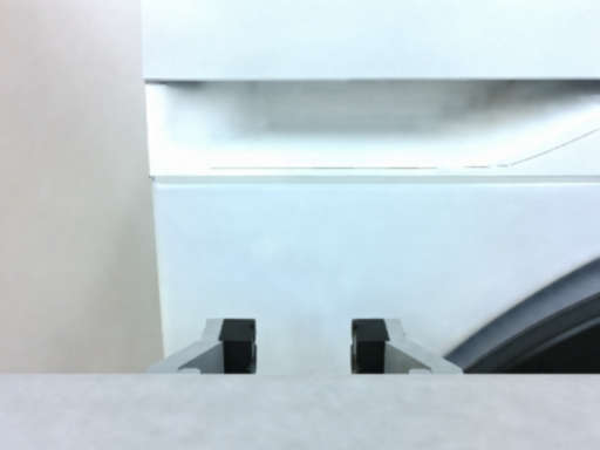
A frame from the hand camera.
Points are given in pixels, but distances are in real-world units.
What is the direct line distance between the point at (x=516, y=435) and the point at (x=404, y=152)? 15.8 centimeters
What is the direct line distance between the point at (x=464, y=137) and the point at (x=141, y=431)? 19.4 centimeters
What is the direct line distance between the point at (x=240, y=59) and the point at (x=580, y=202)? 14.6 centimeters
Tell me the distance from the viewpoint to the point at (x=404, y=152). 26.7 centimeters
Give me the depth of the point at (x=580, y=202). 25.8 centimeters
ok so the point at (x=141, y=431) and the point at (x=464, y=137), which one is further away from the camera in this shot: The point at (x=464, y=137)
